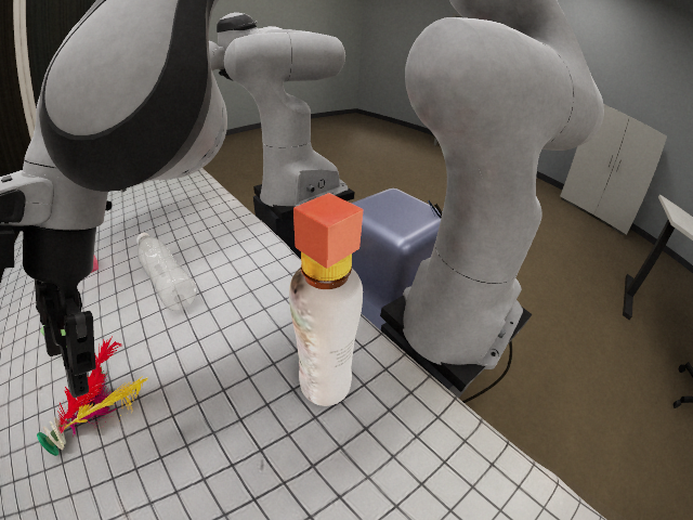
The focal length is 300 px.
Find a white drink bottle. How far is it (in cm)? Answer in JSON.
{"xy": [328, 342], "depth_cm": 25.3}
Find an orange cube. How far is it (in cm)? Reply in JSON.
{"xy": [329, 233], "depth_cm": 19.4}
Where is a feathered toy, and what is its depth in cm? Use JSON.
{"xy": [94, 378], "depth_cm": 27.9}
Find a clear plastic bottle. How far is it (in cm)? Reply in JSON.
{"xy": [161, 277], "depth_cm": 41.2}
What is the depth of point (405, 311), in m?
0.439
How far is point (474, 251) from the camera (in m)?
0.288
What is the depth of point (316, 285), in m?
0.230
